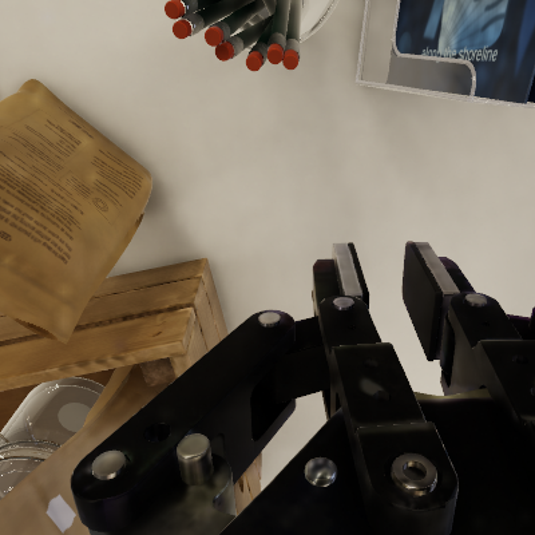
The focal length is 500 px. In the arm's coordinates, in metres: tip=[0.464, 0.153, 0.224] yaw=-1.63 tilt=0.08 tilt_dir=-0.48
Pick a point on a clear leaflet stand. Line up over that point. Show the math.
Clear leaflet stand: pixel (373, 58)
Spot straight below the gripper: (314, 151)
Offset right in the picture ≈ 0.040 m
Offset up in the picture ≈ 0.067 m
Picture right, in the arm's axes = (cos(yaw), sin(yaw)) = (cos(-1.63), sin(-1.63)) = (-0.059, -0.998)
Picture up, in the arm's axes = (-sin(yaw), cos(yaw)) = (0.998, -0.059)
Move = offset right × picture right + offset up × picture up = 0.040 × (-0.059, -0.998) + 0.067 × (0.998, -0.059) = (0.065, -0.044) m
Target = tip + move = (0.464, 0.153) + (0.065, -0.044) = (0.529, 0.109) m
Distance to move = √(0.065² + (-0.044)²) = 0.078 m
Already lined up (within 0.02 m)? 0.078 ≥ 0.02, so no
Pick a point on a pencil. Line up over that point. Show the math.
Pencil: pixel (293, 32)
Spot straight below the gripper: (314, 151)
Offset right in the picture ≈ -0.022 m
Offset up in the picture ≈ 0.077 m
Picture right, in the arm's axes = (cos(yaw), sin(yaw)) = (cos(-1.63), sin(-1.63)) = (-0.059, -0.998)
Picture up, in the arm's axes = (-sin(yaw), cos(yaw)) = (0.998, -0.059)
Move = offset right × picture right + offset up × picture up = -0.022 × (-0.059, -0.998) + 0.077 × (0.998, -0.059) = (0.078, 0.017) m
Target = tip + move = (0.464, 0.153) + (0.078, 0.017) = (0.542, 0.170) m
Distance to move = √(0.078² + 0.017²) = 0.080 m
Already lined up (within 0.02 m)? 0.080 ≥ 0.02, so no
